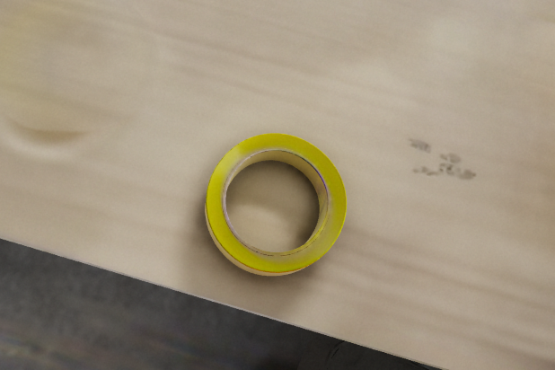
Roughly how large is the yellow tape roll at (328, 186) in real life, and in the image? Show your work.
True size: about 10.9 cm
Edges: (224, 254), (324, 154)
Apparent size = sqrt((324 - 224)^2 + (254 - 154)^2) = 141 px
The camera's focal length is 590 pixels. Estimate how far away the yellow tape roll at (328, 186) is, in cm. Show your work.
Distance from the camera = focal length * true size / apparent size = 590 * 10.9 / 141 = 45.6 cm
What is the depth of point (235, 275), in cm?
45.6
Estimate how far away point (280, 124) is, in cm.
49.3
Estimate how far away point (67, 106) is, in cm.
49.3
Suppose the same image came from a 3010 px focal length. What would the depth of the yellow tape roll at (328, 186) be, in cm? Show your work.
Distance from the camera = focal length * true size / apparent size = 3010 * 10.9 / 141 = 232.7 cm
